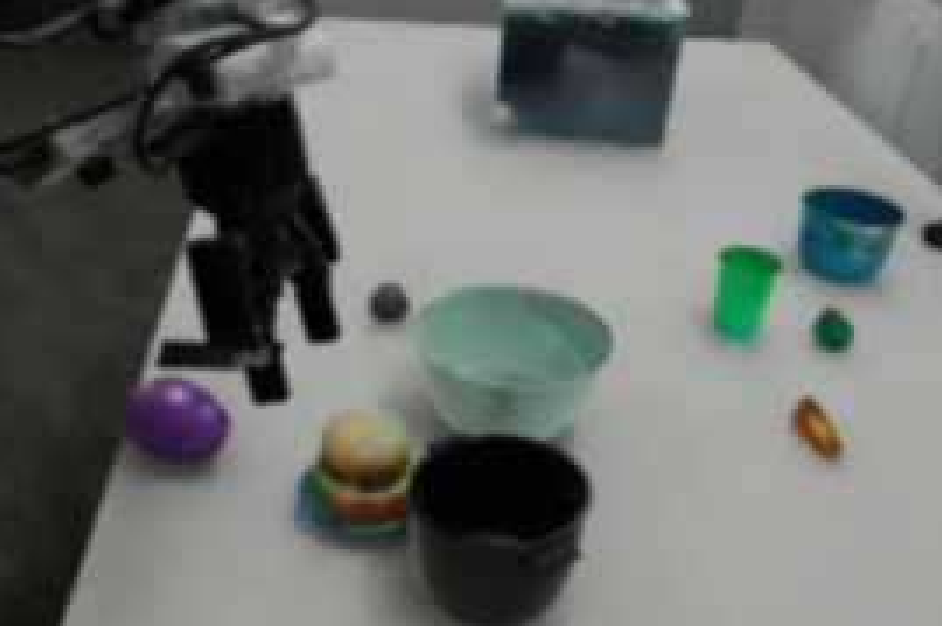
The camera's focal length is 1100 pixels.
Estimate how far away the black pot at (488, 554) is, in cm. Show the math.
Real size ≈ 10.9 cm
Opposite edges: (410, 531), (584, 531)
Apparent size = 584 - 410 = 174 px
Depth = focal length * real size / apparent size = 1100 * 10.9 / 174 = 68.9 cm
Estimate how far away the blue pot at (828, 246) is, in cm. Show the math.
Real size ≈ 9.7 cm
Opposite edges: (798, 228), (892, 243)
Apparent size = sqrt((892 - 798)^2 + (243 - 228)^2) = 95 px
Depth = focal length * real size / apparent size = 1100 * 9.7 / 95 = 112.3 cm
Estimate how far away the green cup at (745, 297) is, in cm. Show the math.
Real size ≈ 9.0 cm
Opposite edges: (741, 338), (750, 249)
Apparent size = sqrt((750 - 741)^2 + (338 - 249)^2) = 89 px
Depth = focal length * real size / apparent size = 1100 * 9.0 / 89 = 111.2 cm
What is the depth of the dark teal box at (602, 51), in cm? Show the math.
Real size ≈ 23.5 cm
Opposite edges: (501, 42), (678, 58)
Apparent size = sqrt((678 - 501)^2 + (58 - 42)^2) = 178 px
Depth = focal length * real size / apparent size = 1100 * 23.5 / 178 = 145.2 cm
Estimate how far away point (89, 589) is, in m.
0.71
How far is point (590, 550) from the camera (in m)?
0.78
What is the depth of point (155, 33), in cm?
56.7
